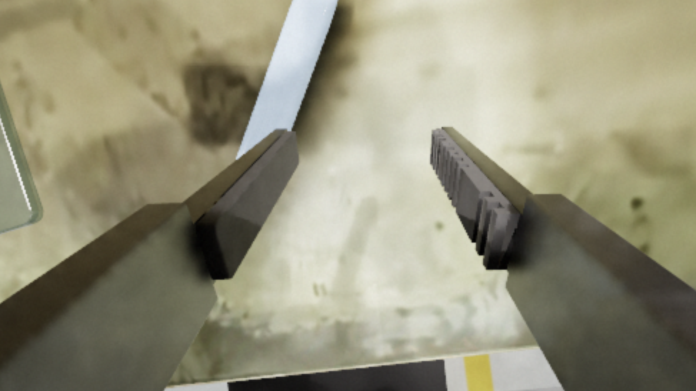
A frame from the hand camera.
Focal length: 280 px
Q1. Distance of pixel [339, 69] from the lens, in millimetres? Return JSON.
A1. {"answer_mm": 170}

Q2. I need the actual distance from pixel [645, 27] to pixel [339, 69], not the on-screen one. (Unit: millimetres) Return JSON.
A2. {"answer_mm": 180}

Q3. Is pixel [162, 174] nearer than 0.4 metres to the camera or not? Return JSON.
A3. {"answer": true}

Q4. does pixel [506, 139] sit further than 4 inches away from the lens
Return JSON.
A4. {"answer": true}

